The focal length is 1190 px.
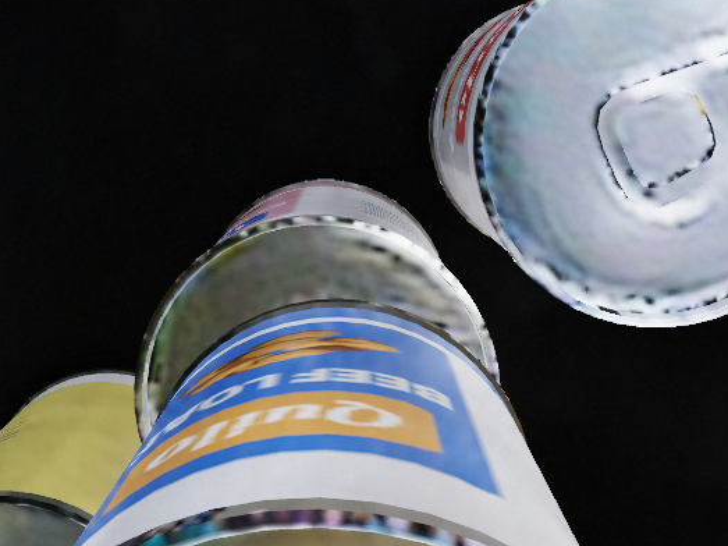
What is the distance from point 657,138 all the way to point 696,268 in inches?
0.77

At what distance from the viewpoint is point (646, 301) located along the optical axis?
17.3cm

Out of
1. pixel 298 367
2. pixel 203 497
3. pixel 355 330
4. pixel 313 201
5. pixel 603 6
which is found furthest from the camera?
pixel 313 201

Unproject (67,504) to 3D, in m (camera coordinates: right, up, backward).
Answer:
(-0.044, -0.035, -0.175)

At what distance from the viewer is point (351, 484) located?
0.265 ft

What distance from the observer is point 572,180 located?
0.170 metres

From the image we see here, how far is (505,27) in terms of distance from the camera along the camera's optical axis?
0.185 meters

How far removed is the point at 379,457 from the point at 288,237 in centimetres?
8.6

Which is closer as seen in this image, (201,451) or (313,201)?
(201,451)

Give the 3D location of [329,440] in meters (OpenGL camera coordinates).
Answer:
(-0.003, -0.013, -0.091)

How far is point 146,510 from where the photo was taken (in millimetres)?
84

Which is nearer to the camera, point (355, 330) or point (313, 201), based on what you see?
point (355, 330)

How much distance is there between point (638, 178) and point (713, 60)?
19 millimetres

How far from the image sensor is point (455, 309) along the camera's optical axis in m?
0.173

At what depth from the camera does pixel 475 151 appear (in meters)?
0.167

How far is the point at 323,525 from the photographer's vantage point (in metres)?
0.073

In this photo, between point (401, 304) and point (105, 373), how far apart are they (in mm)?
105

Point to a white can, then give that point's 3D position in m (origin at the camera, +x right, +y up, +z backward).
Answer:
(636, 113), at (0.039, 0.022, -0.169)
